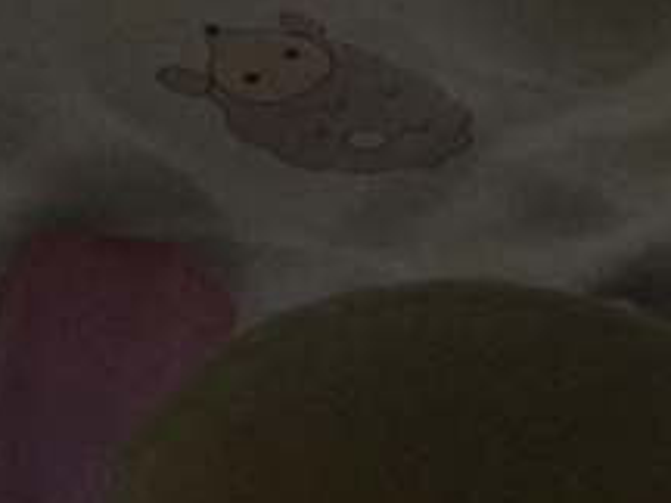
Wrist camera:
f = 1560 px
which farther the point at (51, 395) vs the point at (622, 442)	The point at (51, 395).
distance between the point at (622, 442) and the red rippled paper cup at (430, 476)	3.2 cm.
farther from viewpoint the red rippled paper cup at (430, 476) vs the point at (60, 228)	The point at (60, 228).
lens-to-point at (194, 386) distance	20.1 cm.
